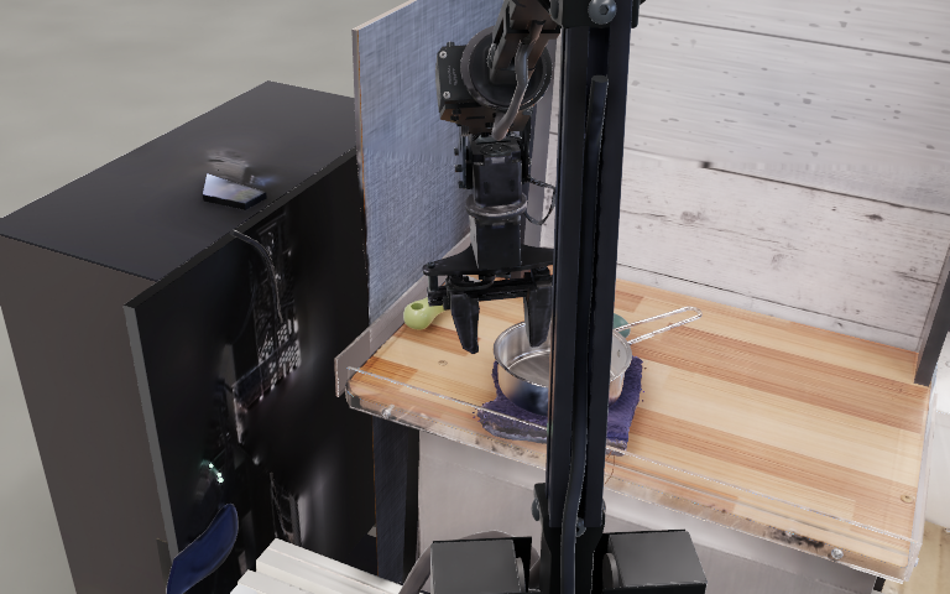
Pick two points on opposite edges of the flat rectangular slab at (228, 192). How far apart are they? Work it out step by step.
True size ≈ 6.0 cm
Opposite edges: (204, 187), (262, 201)
Apparent size = √((262 − 204)² + (201 − 187)²) = 60 px
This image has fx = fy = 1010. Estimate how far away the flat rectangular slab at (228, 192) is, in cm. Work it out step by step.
Distance = focal length × true size ÷ apparent size = 1010 × 6.0 ÷ 60 = 101.0 cm
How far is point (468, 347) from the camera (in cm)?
68.4
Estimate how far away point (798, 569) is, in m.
0.66
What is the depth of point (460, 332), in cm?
67.6
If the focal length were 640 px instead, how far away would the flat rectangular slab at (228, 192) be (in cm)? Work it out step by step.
Distance = focal length × true size ÷ apparent size = 640 × 6.0 ÷ 60 = 64.0 cm
